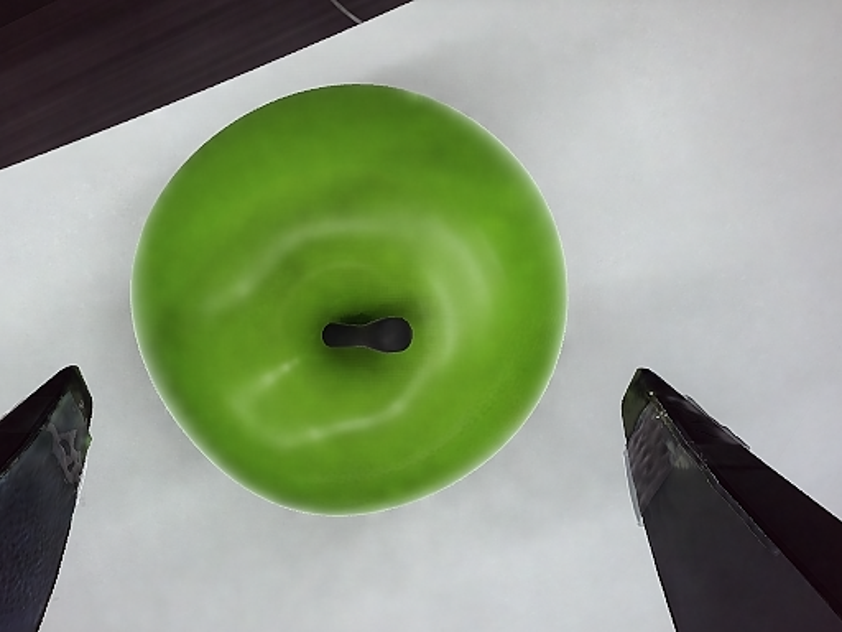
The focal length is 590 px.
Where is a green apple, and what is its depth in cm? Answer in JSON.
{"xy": [387, 275], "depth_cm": 8.6}
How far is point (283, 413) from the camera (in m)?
0.091
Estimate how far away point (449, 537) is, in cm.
17.4
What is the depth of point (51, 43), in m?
0.743
